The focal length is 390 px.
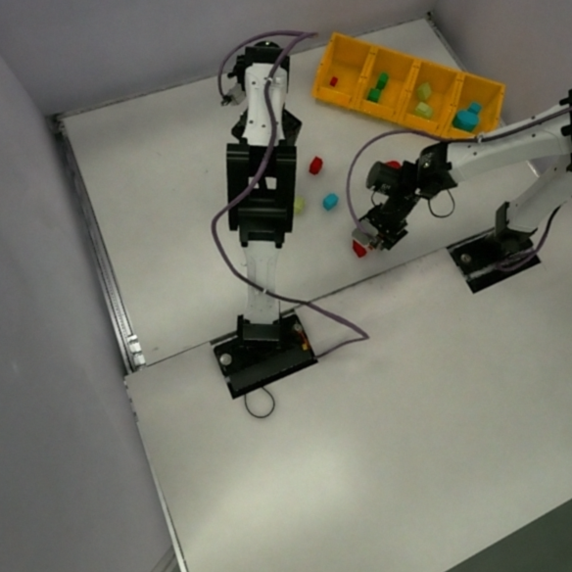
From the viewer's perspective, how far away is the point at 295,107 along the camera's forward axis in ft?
3.58

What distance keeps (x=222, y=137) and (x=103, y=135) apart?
307 mm

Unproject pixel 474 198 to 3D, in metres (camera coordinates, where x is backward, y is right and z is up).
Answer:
(-1.024, 0.492, 0.228)

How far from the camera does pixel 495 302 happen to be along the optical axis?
0.93 metres

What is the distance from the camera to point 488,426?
32.71 inches

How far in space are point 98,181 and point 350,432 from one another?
0.84m

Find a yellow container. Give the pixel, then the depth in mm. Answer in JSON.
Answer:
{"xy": [397, 90], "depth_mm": 1127}

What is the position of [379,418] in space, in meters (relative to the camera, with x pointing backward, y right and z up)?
(-0.826, 0.199, -0.282)

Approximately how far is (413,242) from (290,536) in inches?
27.70

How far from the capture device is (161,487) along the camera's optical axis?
2.503ft

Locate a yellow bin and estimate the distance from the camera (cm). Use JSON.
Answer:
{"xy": [437, 79], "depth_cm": 109.5}

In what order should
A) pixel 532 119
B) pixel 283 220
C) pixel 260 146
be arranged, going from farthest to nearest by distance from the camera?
1. pixel 532 119
2. pixel 283 220
3. pixel 260 146

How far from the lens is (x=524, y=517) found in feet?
2.54

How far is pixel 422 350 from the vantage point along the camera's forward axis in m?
0.88

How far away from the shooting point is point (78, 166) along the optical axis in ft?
3.27

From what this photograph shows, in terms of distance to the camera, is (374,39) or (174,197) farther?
(374,39)

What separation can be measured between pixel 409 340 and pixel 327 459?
31.7cm

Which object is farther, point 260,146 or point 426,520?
point 426,520

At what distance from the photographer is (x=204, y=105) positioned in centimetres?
107.8
